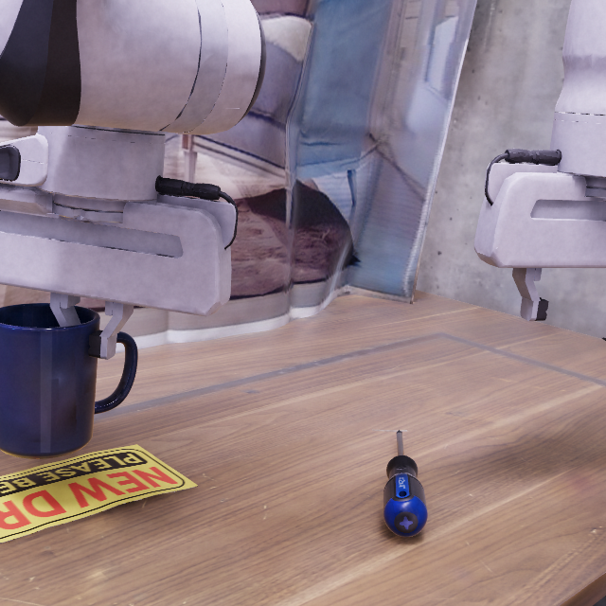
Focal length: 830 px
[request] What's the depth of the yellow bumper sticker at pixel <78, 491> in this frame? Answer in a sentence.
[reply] The yellow bumper sticker at pixel <78, 491> appears at a camera distance of 67.0 cm.
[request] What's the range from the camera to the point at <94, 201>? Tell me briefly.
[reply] The point at <94, 201> is at a depth of 56.9 cm.
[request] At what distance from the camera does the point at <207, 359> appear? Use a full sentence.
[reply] The camera's distance to the point at <207, 359> comes out to 105.4 cm.
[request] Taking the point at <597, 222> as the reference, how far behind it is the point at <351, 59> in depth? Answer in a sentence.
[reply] The additional distance from the camera to the point at <351, 59>, beyond the point at <597, 222>, is 61.7 cm.
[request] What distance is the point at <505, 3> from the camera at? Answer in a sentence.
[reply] The point at <505, 3> lies at roughly 140.9 cm from the camera.
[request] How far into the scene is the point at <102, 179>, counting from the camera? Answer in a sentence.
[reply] The camera is separated from the point at <102, 179> by 55.5 cm.
